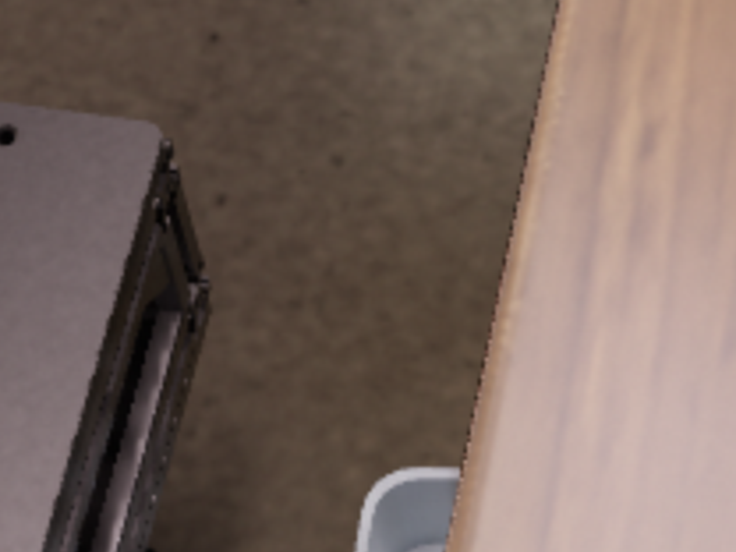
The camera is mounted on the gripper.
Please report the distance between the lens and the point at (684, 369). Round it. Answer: Approximately 0.34 m
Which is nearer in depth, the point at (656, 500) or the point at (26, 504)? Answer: The point at (656, 500)
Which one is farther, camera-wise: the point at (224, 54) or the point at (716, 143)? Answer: The point at (224, 54)
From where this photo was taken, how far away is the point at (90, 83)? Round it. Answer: Approximately 1.44 m
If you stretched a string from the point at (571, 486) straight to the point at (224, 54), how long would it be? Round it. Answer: Approximately 1.12 m
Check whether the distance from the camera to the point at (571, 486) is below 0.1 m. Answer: No
